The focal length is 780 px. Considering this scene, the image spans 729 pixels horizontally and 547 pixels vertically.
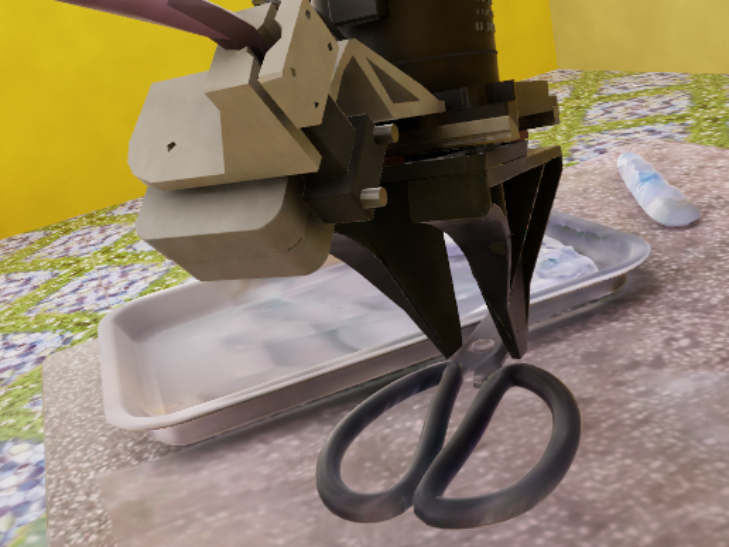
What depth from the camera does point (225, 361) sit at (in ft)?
1.483

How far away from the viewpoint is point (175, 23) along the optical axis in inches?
5.53

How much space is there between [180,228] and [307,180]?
0.102 ft

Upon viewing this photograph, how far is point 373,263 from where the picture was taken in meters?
0.269

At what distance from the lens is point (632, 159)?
0.606m

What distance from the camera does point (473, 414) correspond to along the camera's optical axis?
263 millimetres

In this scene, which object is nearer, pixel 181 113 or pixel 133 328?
pixel 181 113

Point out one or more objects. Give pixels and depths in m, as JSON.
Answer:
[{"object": "long pale blue strip", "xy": [639, 181], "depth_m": 0.565}, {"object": "black scissors", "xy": [457, 513], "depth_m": 0.220}]

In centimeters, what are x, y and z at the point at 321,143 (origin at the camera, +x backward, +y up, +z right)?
(-15.9, 2.6, -0.9)

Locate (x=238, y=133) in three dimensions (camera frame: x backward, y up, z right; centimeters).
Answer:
(-15.3, 2.8, -2.5)

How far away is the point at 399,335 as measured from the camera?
0.436 m

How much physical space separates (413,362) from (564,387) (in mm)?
138

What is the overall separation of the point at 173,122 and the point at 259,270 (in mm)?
41

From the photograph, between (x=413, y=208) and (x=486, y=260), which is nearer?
(x=413, y=208)

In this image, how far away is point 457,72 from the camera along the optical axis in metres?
0.232

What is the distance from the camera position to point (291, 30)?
0.458 ft

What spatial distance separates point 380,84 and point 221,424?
0.231 meters

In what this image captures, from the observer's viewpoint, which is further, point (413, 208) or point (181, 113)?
point (413, 208)
